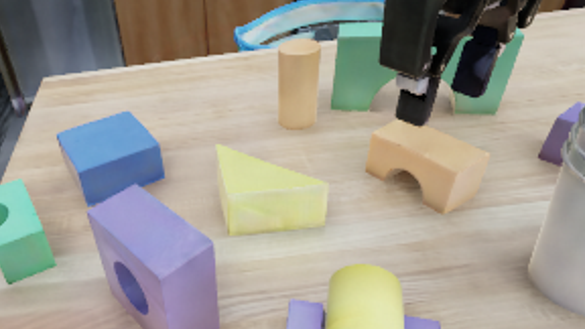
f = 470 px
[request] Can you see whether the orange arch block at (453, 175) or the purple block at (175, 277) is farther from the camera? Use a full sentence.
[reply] Between the orange arch block at (453, 175) and the purple block at (175, 277), the object deeper in the scene is the orange arch block.
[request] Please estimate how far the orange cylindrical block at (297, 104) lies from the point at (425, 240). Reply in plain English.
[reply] Straight-line distance, the orange cylindrical block at (297, 104) to the point at (425, 240): 7.1 inches.
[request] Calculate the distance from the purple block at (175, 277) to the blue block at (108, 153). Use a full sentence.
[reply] The actual distance between the purple block at (175, 277) and the blue block at (108, 153) is close to 7.5 inches.
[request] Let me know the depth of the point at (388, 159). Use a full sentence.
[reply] Relative to the camera, the point at (388, 159) sits at a depth of 16.2 inches.
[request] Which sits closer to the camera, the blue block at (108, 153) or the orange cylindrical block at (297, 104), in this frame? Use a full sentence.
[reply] From the camera's viewpoint, the closer of the blue block at (108, 153) and the orange cylindrical block at (297, 104) is the blue block.
